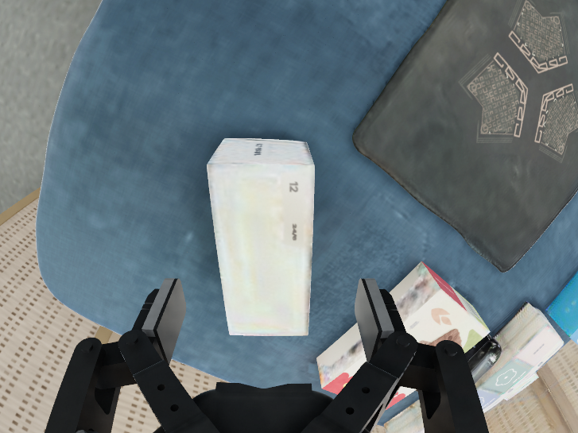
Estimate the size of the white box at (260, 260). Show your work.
Physical size ≈ 13.7 cm
Endpoints: (260, 139), (260, 335)
Size in the image = 335 − 139 = 196 px
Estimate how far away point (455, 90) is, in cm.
19.1
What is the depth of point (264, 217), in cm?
18.4
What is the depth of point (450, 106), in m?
0.198
